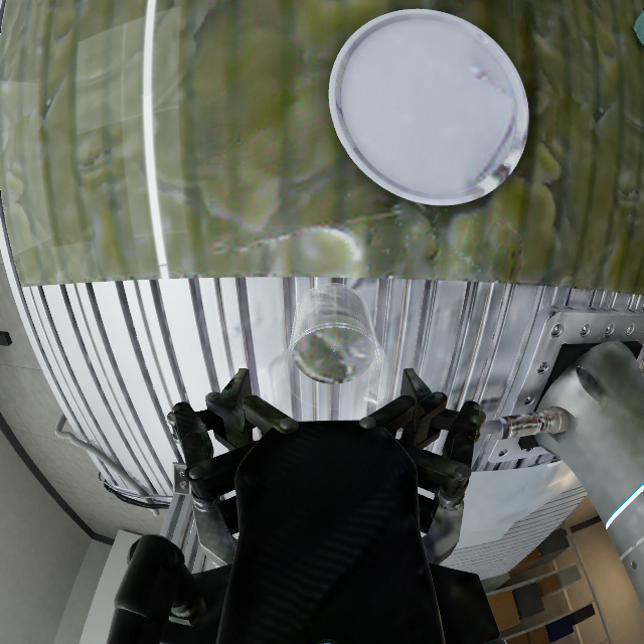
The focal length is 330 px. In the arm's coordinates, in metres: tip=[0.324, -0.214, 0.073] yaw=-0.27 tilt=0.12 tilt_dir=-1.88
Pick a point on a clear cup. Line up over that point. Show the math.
Clear cup: at (335, 377)
Where the gripper would land: (325, 357)
Offset right in the picture ≈ 0.007 m
Offset up in the picture ≈ -0.019 m
Picture right, in the arm's axes = (cos(yaw), sin(yaw)) = (cos(-0.27), sin(-0.27)) = (0.964, -0.267)
Picture up, in the arm's axes = (-sin(yaw), cos(yaw)) = (0.267, 0.964)
Move = offset right × picture right + offset up × picture up = 0.007 × (0.964, -0.267) + (-0.019) × (0.267, 0.964) = (0.002, -0.020) m
Goal = tip + move = (0.324, -0.214) + (0.002, -0.020) = (0.326, -0.234) m
Distance to move = √(0.002² + (-0.020)²) = 0.02010 m
Lined up before moving (within 0.02 m)? 0.02010 ≥ 0.02, so no
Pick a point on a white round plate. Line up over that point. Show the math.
White round plate: at (397, 122)
Where the gripper would land: (325, 357)
Offset right in the picture ≈ 0.050 m
Offset up in the picture ≈ 0.163 m
Picture right, in the arm's axes = (cos(yaw), sin(yaw)) = (cos(-0.27), sin(-0.27)) = (0.964, -0.267)
Picture up, in the arm's axes = (-sin(yaw), cos(yaw)) = (0.267, 0.964)
Move = offset right × picture right + offset up × picture up = 0.050 × (0.964, -0.267) + 0.163 × (0.267, 0.964) = (0.092, 0.144) m
Goal = tip + move = (0.324, -0.214) + (0.092, 0.144) = (0.416, -0.070) m
Distance to move = √(0.092² + 0.144²) = 0.171 m
Lined up before moving (within 0.02 m)? 0.171 ≥ 0.02, so no
